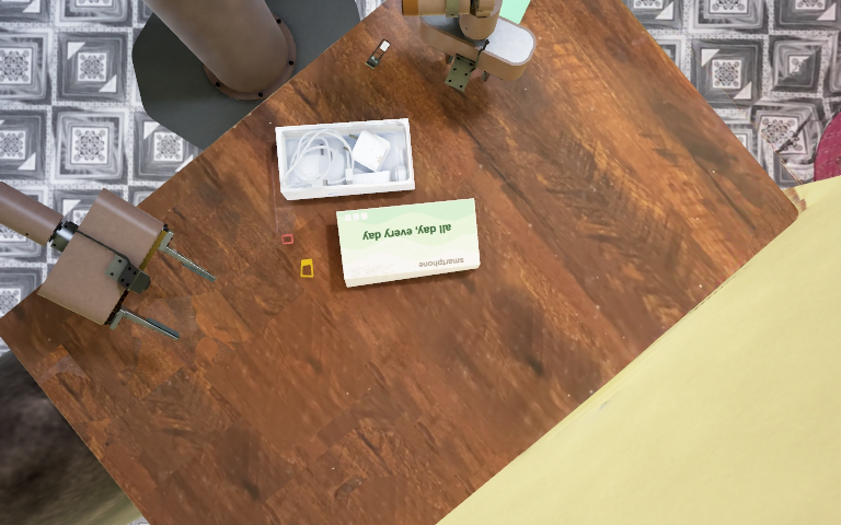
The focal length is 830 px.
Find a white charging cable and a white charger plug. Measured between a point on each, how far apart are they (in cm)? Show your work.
White charging cable: pixel (349, 170), depth: about 114.9 cm
White charger plug: pixel (379, 148), depth: about 114.9 cm
Difference in the image plane: about 5.1 cm
Depth difference = 114.9 - 114.9 = 0.0 cm
Total distance = sqrt(difference in the image plane^2 + depth difference^2) = sqrt(5.1^2 + 0.0^2) = 5.1 cm
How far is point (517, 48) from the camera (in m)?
0.99
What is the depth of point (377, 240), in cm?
112.4
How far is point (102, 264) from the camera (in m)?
0.99
